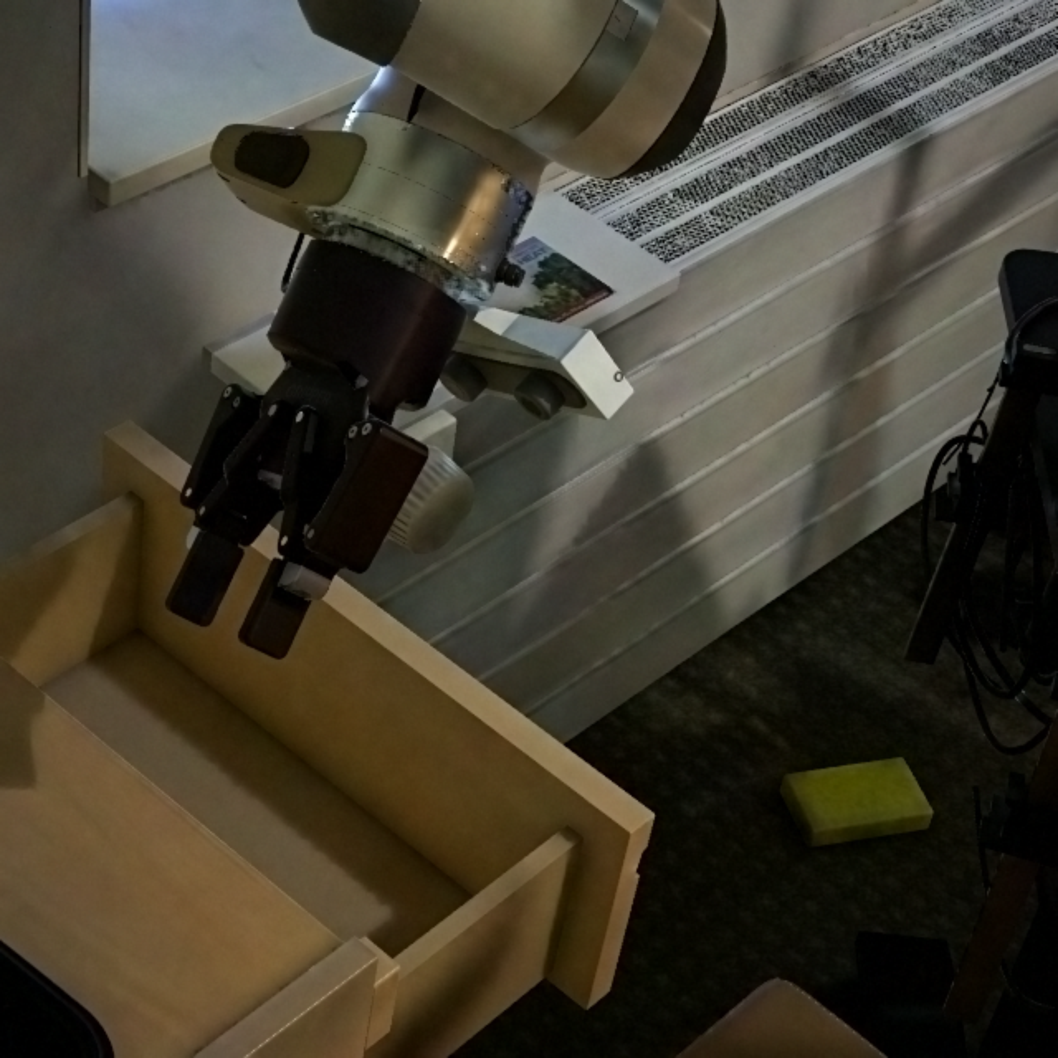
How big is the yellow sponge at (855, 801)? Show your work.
Physical size ~ 11.7 cm
Edges: (790, 812), (922, 791)
Size in the image = sqrt((922 - 790)**2 + (812 - 791)**2) = 134 px
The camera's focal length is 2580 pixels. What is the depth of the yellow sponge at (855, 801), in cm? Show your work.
Distance from the camera = focal length * physical size / size in the image = 2580 * 11.7 / 134 = 225.3 cm
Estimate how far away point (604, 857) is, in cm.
127.5
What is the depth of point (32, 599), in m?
1.386
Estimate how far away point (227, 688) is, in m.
1.445
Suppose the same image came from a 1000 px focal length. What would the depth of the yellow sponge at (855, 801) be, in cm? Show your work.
Distance from the camera = focal length * physical size / size in the image = 1000 * 11.7 / 134 = 87.3 cm
